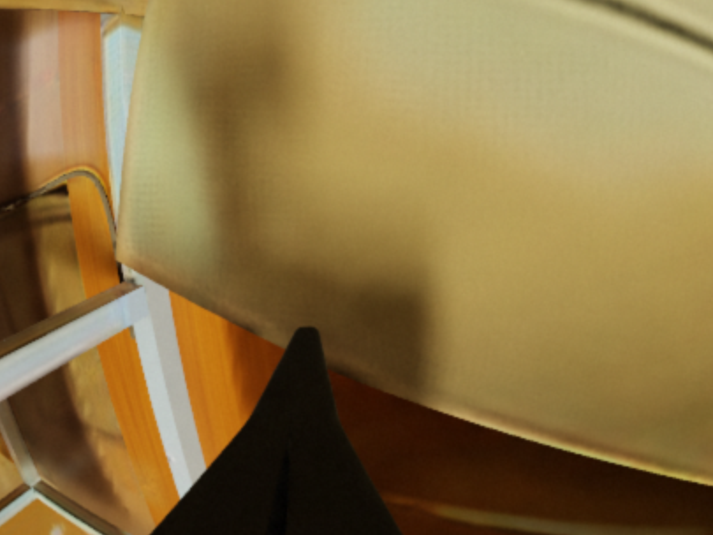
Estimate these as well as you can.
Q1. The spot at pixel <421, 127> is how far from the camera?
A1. 0.121 m

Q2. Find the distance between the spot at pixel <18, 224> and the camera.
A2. 0.443 m

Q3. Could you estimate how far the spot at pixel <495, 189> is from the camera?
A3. 0.118 m

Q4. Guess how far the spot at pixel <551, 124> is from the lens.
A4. 0.109 m

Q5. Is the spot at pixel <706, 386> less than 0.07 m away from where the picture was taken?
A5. no

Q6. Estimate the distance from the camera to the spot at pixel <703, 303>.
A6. 0.106 m

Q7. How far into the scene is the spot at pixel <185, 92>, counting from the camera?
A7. 0.138 m

